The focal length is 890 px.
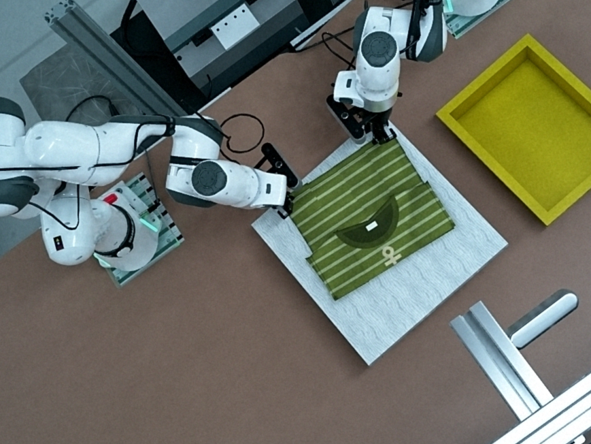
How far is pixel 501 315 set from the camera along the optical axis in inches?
77.92

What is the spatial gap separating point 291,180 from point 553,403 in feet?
3.653

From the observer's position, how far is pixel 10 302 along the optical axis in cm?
231.6

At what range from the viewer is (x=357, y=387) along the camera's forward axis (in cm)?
202.2

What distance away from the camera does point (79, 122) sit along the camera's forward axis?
2.754 meters

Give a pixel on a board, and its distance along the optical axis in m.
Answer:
[464, 251], 1.934 m

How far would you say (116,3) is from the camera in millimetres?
3395

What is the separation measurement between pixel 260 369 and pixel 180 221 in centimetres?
43.2

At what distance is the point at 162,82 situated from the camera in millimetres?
3060

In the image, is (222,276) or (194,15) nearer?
(222,276)

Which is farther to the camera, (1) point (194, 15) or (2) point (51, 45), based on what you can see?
(2) point (51, 45)

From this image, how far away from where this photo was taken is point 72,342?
223.9 centimetres

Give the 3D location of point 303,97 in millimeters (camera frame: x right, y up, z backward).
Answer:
(21, 314, -2251)

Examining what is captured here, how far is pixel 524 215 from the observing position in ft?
6.644

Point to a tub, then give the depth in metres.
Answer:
[538,121], 2.069 metres

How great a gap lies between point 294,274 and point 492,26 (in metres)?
0.778

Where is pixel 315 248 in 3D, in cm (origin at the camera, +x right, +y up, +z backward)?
(4.6, -5.9, -201.9)

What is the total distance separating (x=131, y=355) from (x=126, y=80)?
738 millimetres
